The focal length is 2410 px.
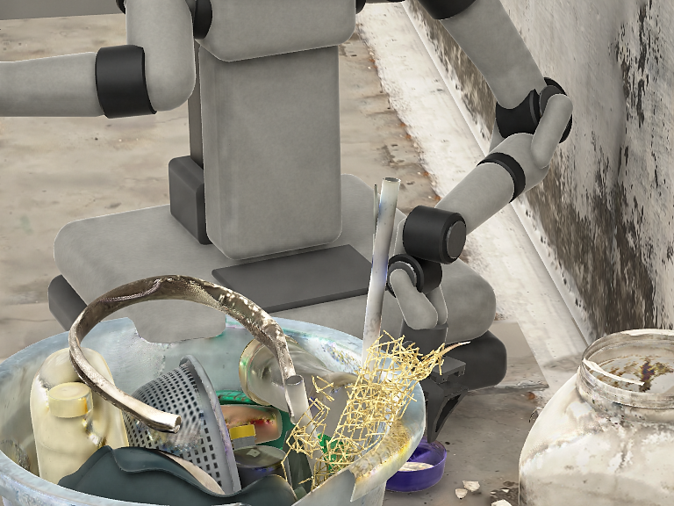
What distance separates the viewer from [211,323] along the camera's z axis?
9.844ft

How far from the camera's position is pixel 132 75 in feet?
9.529

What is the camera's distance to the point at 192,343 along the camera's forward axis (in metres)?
2.863

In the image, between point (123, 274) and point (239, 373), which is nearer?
point (239, 373)

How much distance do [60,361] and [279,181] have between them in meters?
0.560

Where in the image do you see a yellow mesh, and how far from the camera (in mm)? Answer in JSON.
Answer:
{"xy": [433, 359], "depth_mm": 2516}

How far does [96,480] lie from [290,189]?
2.364ft

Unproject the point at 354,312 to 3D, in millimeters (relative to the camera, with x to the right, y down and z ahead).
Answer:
(22, 75, 3048)

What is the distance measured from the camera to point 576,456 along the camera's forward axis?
7.873 feet

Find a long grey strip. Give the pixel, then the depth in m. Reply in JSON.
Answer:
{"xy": [376, 295], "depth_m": 2.698}

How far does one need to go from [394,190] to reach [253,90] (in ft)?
1.465

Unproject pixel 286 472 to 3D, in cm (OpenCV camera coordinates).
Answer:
(-5.6, 24.3, 266.8)

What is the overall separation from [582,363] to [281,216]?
30.38 inches

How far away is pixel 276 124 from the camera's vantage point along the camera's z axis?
307.8 cm

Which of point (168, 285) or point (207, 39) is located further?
point (207, 39)

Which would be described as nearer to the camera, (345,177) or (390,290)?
(390,290)

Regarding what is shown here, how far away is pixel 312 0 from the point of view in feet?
9.849

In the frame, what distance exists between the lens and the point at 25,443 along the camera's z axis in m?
2.753

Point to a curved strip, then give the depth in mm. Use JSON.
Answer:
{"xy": [84, 370], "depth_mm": 2582}

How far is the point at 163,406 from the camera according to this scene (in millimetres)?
2677
